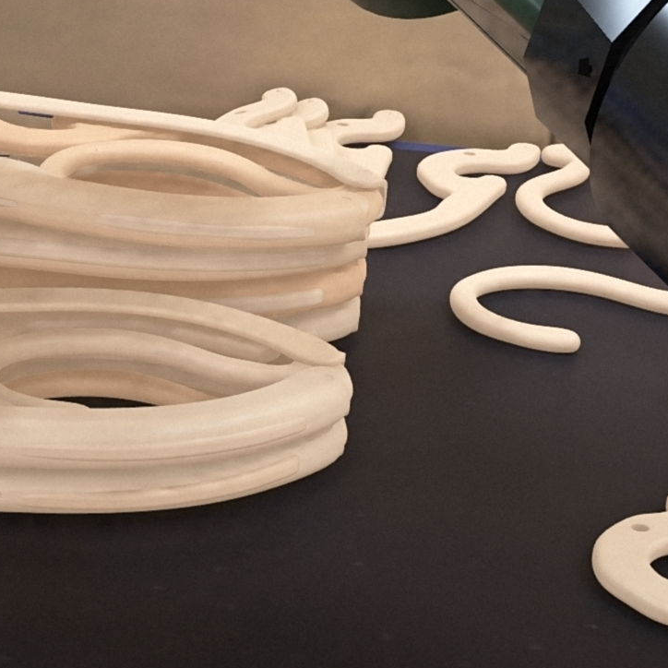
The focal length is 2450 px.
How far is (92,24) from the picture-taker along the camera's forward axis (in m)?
0.743

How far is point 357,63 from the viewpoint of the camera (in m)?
0.746

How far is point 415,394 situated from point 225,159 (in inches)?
2.93

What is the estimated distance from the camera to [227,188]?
587 millimetres

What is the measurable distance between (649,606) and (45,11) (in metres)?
0.350

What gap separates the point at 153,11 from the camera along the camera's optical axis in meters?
0.741

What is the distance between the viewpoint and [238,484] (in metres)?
0.487

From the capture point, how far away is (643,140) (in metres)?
0.364

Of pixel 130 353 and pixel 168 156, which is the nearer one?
pixel 130 353

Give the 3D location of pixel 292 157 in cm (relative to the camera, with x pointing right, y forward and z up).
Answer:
(-1.0, 57.9, 4.2)

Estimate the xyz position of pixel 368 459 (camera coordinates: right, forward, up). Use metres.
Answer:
(0.007, 0.519, -0.027)

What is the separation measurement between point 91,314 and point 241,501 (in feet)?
0.210

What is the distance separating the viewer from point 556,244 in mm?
660

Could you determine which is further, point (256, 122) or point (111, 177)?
point (256, 122)

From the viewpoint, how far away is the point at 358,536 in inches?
19.06

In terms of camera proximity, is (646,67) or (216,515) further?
(216,515)
